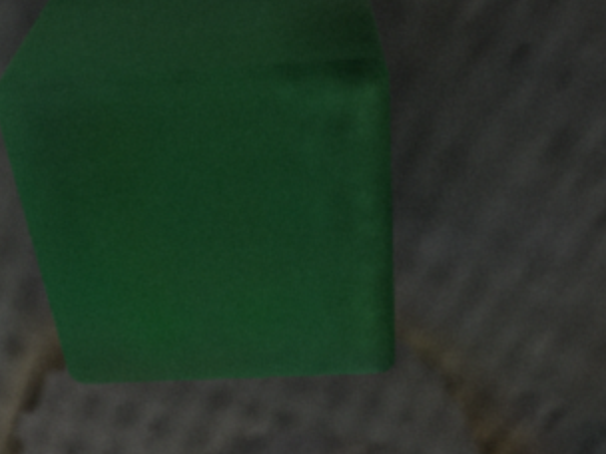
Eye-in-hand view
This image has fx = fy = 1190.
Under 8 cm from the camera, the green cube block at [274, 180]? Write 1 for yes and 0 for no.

0

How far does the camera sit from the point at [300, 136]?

about 17.4 cm

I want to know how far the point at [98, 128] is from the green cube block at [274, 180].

about 2.6 cm

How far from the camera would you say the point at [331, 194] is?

about 17.8 cm

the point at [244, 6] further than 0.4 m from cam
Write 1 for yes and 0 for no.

0

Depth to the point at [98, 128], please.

about 17.3 cm

